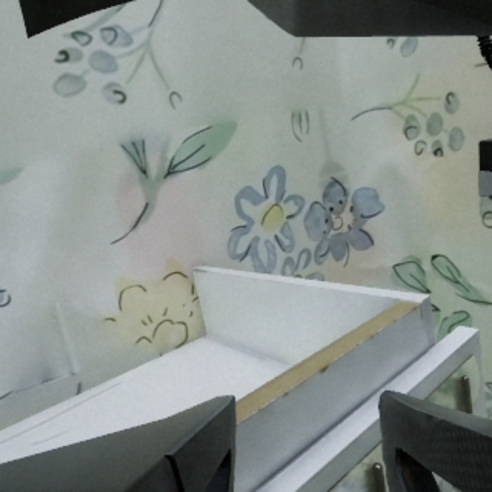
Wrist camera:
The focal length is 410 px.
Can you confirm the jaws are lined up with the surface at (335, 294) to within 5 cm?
Yes
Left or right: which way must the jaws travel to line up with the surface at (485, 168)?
Right
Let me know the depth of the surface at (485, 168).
Roughly 33.1 cm
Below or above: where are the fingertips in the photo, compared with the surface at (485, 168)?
Below
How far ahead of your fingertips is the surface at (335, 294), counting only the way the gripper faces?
Roughly 15.4 cm
